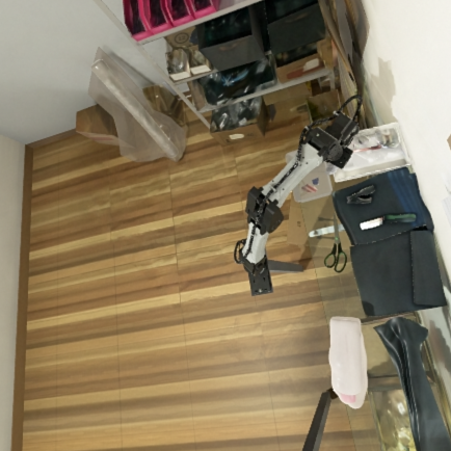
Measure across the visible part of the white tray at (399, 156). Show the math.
Real size ≈ 17.1 cm
Edge pixels: (363, 129), (373, 174)
Size in the image = √((373 - 363)² + (174 - 129)²) = 46 px
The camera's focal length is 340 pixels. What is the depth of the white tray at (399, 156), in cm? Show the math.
Depth = focal length · real size / size in the image = 340 · 17.1 / 46 = 126.4 cm
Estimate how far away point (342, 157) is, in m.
1.041
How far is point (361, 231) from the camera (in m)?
1.148
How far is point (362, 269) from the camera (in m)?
1.123
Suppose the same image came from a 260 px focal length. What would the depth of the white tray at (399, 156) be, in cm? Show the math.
Depth = focal length · real size / size in the image = 260 · 17.1 / 46 = 96.7 cm
